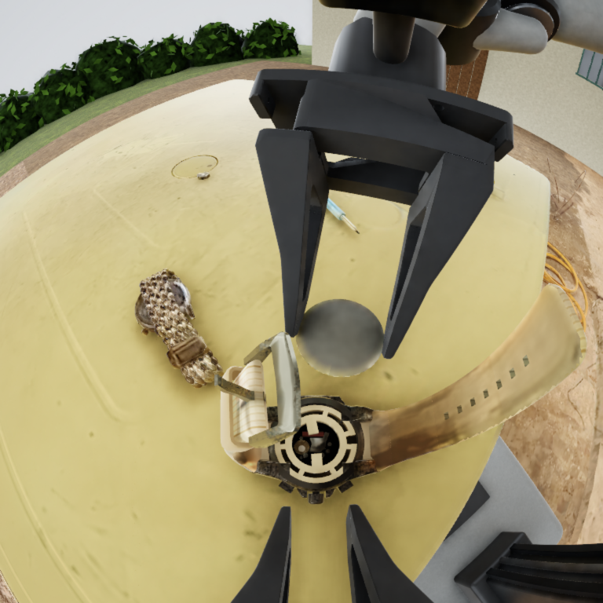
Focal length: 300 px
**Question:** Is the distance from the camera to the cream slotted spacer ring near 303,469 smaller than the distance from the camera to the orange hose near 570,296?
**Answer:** yep

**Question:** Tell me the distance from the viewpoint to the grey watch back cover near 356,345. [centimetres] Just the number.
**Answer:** 12.5

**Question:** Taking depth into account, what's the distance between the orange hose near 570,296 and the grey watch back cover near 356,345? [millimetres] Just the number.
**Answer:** 1505

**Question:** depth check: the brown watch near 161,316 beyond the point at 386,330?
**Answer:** yep

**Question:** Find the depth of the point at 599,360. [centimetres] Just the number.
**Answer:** 82.0

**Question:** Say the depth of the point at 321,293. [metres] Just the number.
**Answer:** 0.181

